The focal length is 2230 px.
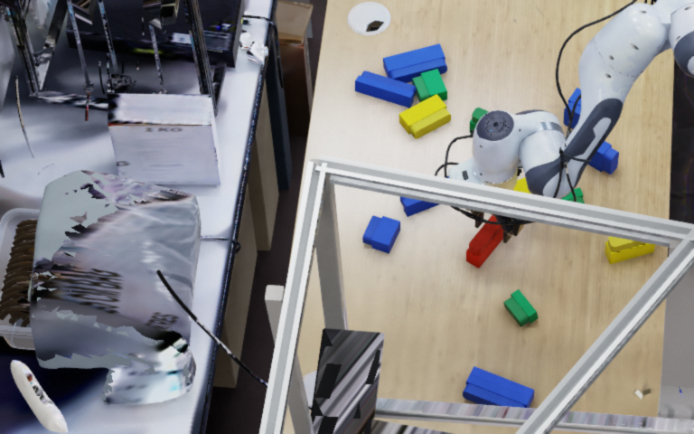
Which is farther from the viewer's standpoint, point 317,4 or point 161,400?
point 317,4

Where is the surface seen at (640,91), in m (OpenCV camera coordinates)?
(0.621, -0.265, 4.724)

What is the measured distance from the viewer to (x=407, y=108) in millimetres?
4726

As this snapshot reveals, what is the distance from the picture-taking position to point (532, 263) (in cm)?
449.3

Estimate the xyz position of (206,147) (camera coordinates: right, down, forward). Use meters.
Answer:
(-0.282, -0.139, 4.478)

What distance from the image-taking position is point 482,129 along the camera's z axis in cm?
419.9

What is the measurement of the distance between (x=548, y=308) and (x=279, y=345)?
1.30 m

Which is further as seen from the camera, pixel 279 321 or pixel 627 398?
pixel 627 398

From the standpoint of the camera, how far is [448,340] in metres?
4.40

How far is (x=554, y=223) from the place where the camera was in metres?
3.36

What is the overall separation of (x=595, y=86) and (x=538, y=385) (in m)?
0.62

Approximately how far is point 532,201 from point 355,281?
46.12 inches

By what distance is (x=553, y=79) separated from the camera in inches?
187.11

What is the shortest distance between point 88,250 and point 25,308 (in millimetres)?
216

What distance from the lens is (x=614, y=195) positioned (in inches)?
180.22

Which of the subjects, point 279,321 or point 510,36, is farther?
point 510,36

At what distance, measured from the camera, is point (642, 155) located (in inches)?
182.31
